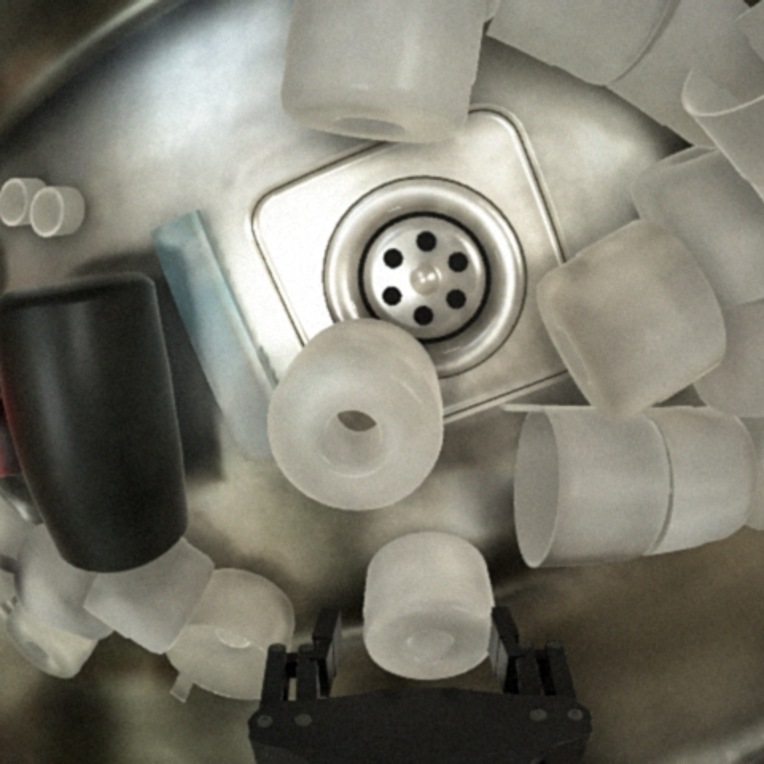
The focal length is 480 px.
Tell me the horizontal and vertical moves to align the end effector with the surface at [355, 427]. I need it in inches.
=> 0.9 left; 3.0 up
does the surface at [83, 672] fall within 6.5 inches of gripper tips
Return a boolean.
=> False
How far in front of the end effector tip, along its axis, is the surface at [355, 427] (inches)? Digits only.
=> 0.7
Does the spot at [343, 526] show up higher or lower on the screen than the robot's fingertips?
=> Higher
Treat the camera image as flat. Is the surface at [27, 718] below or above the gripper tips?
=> Below
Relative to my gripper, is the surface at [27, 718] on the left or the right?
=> left
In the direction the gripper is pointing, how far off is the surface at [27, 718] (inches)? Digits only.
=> 0.6
